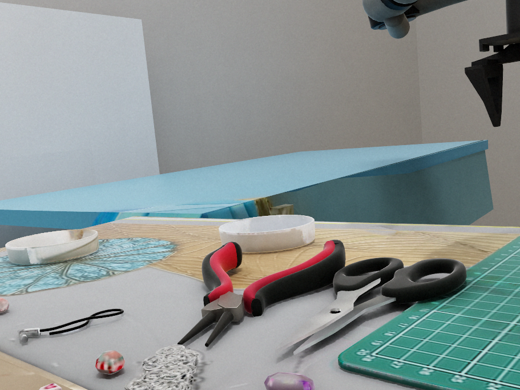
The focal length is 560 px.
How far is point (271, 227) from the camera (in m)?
0.44
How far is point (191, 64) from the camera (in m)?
1.54
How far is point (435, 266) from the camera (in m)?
0.27
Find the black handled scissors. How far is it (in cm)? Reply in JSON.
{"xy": [345, 281], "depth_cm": 26.2}
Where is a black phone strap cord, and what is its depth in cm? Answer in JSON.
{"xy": [27, 332], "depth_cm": 25.2}
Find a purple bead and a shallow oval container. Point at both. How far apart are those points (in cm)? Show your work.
Purple bead: at (287, 382), depth ≈ 16.9 cm
Shallow oval container: at (89, 241), depth ≈ 42.7 cm
Gap in the image plane ≈ 12.6 cm
Depth gap = 42.7 - 16.9 = 25.8 cm
Straight-line distance = √(gap in the image plane² + depth gap²) = √(12.6² + 25.8²) = 28.7 cm
